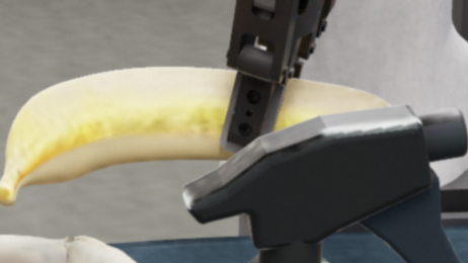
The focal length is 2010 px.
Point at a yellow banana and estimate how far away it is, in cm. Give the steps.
Pixel: (193, 106)
Endpoints: (104, 71), (124, 163)
Size in pixels = sqrt((124 - 104)^2 + (163 - 71)^2) = 94 px
Real size: about 4.3 cm
Distance = focal length * real size / size in pixels = 2010 * 4.3 / 94 = 91.9 cm
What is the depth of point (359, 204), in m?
0.59
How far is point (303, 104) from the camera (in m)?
0.90
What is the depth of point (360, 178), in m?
0.59
